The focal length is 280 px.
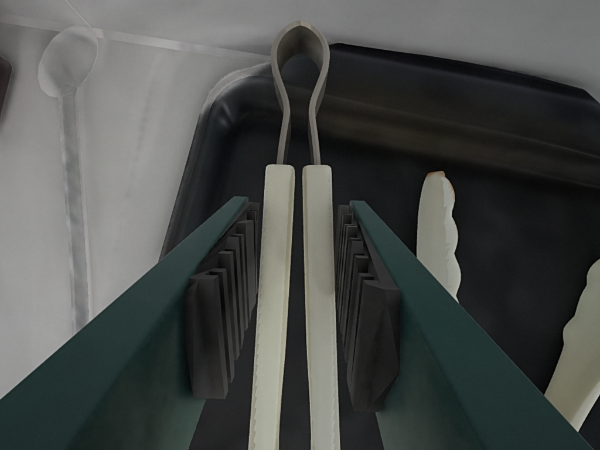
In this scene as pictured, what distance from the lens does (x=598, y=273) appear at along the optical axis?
0.552 ft

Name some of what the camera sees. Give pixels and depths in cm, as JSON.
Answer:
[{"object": "clear plastic spoon", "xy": [73, 71], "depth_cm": 17.5}]

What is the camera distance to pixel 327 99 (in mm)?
161

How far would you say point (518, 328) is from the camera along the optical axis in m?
0.169

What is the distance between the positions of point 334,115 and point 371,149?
0.031m

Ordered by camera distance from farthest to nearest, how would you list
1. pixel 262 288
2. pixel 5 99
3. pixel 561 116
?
pixel 5 99
pixel 561 116
pixel 262 288

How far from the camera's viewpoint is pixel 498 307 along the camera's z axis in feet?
0.559

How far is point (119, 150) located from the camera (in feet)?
0.586

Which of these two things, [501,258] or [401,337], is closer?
[401,337]

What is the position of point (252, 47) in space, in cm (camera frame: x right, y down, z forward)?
(-2.9, -11.1, 17.7)

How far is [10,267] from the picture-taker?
0.172 m

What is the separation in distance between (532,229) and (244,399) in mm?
202

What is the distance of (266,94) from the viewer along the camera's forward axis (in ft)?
0.550

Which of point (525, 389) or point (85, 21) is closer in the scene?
point (525, 389)

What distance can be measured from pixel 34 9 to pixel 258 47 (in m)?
0.138

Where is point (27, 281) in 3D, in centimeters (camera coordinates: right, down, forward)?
(-16.5, 3.4, 17.1)

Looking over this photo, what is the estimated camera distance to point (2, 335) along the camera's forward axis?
169mm

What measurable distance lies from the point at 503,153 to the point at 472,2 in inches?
3.33
